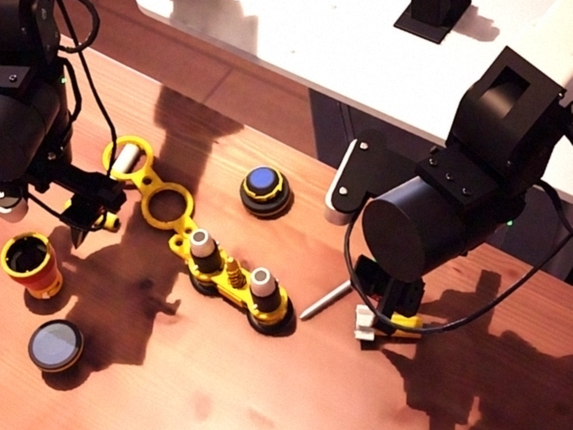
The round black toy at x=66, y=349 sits 894mm from the camera.
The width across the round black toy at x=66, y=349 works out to 52mm.
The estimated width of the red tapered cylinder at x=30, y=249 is 47mm.
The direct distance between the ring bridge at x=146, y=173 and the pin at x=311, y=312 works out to 241mm.
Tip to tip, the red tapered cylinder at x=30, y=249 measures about 74mm.
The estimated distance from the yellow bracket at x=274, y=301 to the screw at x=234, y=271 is 46mm.
